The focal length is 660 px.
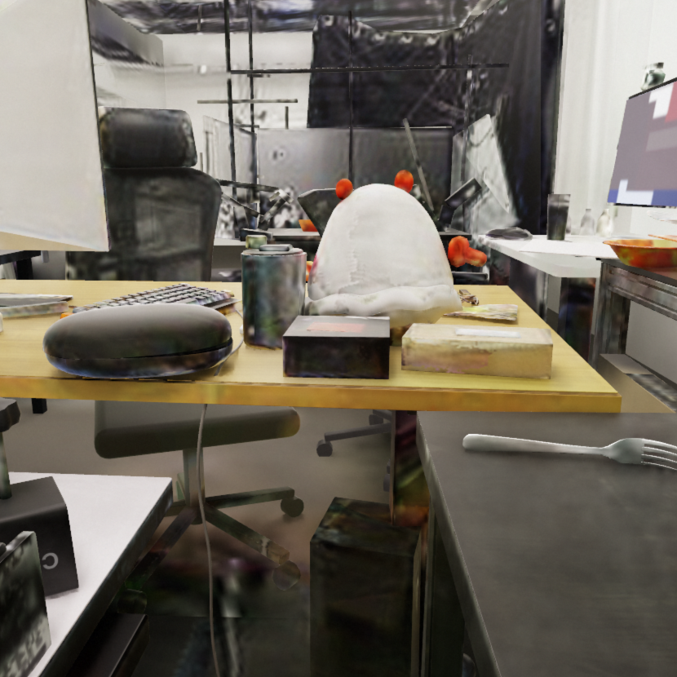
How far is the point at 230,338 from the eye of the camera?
0.75 meters

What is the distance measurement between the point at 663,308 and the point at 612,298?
27.2cm

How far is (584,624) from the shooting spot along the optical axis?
0.35 meters

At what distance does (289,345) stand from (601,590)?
416mm

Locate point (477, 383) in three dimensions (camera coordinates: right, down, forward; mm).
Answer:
(147, 48, 704)

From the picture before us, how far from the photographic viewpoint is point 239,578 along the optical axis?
165.0 centimetres

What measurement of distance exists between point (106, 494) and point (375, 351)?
1.039 ft

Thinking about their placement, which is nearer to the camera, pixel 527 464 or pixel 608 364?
pixel 527 464

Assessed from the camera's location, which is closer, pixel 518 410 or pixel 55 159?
pixel 518 410

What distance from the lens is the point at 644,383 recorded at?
1.08 m

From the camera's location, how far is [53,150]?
89.4 cm

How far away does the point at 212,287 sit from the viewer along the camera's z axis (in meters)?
1.38

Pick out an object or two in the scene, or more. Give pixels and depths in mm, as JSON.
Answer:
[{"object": "small box", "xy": [423, 356], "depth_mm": 743}, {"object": "white dome", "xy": [366, 272], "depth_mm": 821}, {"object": "tall black box", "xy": [354, 549], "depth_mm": 1025}]

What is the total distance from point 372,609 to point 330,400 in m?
0.49

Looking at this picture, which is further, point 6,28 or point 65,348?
point 6,28

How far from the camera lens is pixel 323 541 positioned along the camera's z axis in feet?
3.43

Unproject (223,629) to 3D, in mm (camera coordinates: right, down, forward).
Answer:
(-256, 646, 1459)

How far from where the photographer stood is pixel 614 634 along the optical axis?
338mm
